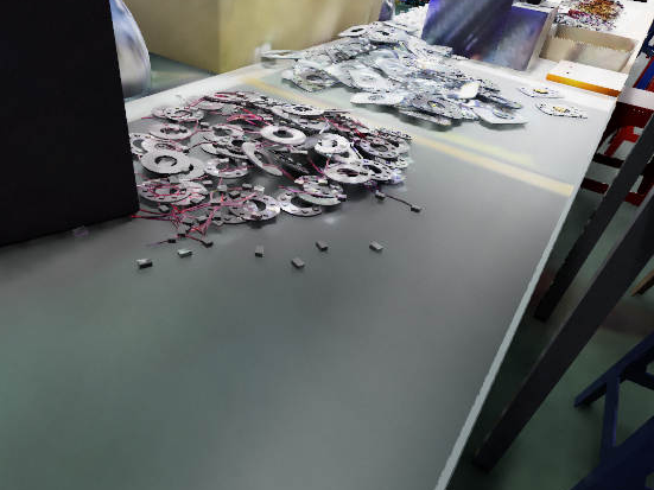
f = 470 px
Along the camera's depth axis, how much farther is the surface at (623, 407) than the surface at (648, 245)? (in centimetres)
Subtracting the depth of the surface at (648, 245) from that of the surface at (623, 407) gives 56.3 cm.
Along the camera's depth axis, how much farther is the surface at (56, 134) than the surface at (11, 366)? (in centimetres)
Subtracting the depth of the surface at (11, 366) from that of the surface at (56, 134) gives 5.9 cm.
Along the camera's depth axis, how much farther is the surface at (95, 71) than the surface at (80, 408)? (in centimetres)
Subtracting the depth of the surface at (80, 408) from that of the surface at (95, 71) gives 7.2 cm.
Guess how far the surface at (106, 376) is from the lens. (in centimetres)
In this image, the depth of the surface at (106, 376) is roughly 21.7 cm.
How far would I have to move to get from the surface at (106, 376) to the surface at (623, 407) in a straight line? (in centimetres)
The straight-line distance between the surface at (106, 376) and the surface at (623, 407) is 139.6 cm.
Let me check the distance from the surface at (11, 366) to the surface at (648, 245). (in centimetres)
The 3D distance between the surface at (11, 366) and the surface at (648, 245) comes to 74.8 cm.
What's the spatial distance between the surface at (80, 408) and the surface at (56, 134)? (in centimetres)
In the real scene, the surface at (80, 408) and the surface at (56, 134) are separated by 16.3 cm, point to point.
